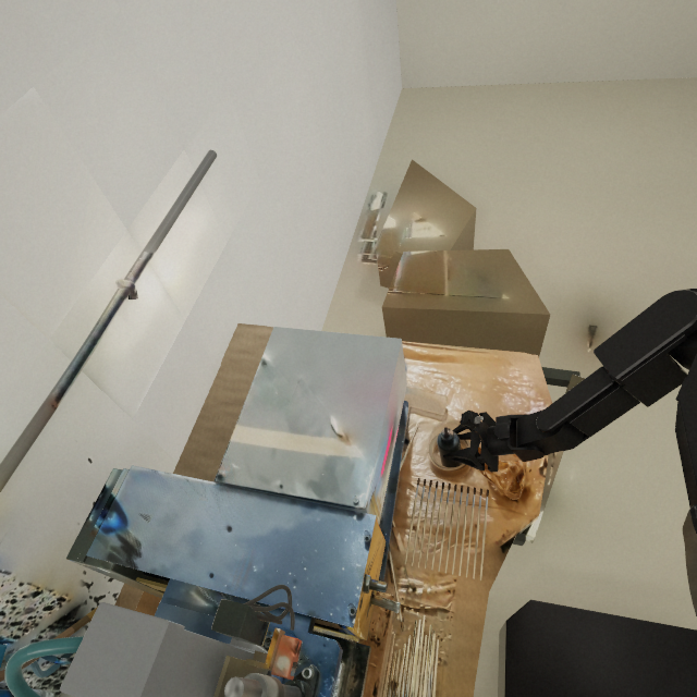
Q1. the depth at the black ink bottle at (447,439)?
(1) 98.1 cm (2) 159.7 cm
A1. (1)

Q2. How far does the camera sit from the spot at pixel (692,591)?
(1) 60.8 cm (2) 115.1 cm
A2. (1)

Q3. Where along the depth axis is the spot at pixel (363,521), counting from the camera?
(1) 60.1 cm (2) 26.6 cm (3) 40.0 cm (4) 17.7 cm
A3. (1)

Q4. Estimate the camera's range to the spot at pixel (236,485).
(1) 64.9 cm (2) 30.1 cm
A4. (1)

Q5. Range to the spot at pixel (484,529)?
(1) 215.6 cm (2) 98.2 cm
A5. (2)

Q6. Not the pixel distance, the real one: how far is the spot at pixel (484,529) from the black ink bottle at (447,439)?
(1) 19.4 cm (2) 11.7 cm (3) 32.0 cm (4) 52.8 cm
A6. (1)

Q7. At what distance from the camera does the spot at pixel (291,448) appear?
(1) 66.9 cm (2) 97.6 cm (3) 45.8 cm
A7. (1)

